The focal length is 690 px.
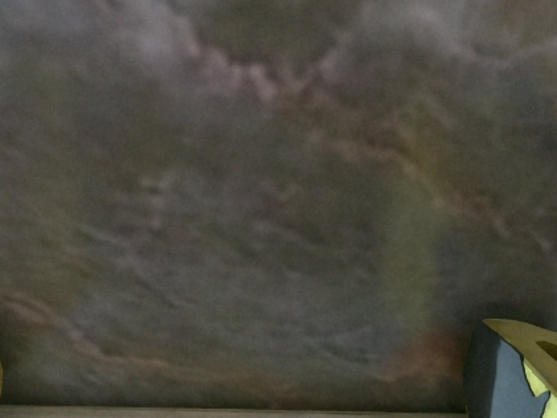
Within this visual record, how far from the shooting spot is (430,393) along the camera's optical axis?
106 mm

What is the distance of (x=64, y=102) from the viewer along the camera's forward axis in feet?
0.26

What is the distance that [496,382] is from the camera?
0.09m

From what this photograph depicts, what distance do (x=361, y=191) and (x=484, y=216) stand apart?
16mm

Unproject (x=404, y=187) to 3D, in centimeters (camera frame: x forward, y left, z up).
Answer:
(8.8, -1.6, 0.3)

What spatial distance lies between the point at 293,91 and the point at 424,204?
23 mm

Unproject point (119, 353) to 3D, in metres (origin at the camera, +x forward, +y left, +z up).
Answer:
(0.099, 0.023, -0.021)

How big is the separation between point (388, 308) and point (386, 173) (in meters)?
0.02

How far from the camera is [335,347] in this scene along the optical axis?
0.10 meters

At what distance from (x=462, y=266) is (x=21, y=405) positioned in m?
0.07

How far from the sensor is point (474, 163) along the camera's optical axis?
0.09 meters

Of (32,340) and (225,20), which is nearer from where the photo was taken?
(225,20)

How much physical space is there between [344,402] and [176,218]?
40 mm

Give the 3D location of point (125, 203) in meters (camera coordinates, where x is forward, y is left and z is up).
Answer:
(0.087, 0.020, 0.001)

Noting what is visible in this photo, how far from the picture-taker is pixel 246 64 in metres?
0.08

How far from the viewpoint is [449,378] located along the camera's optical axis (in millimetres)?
104

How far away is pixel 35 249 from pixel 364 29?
0.166 ft

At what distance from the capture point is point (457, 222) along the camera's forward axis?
91 mm

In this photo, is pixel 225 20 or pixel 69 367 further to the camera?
pixel 69 367

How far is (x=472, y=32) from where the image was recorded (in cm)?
7.9
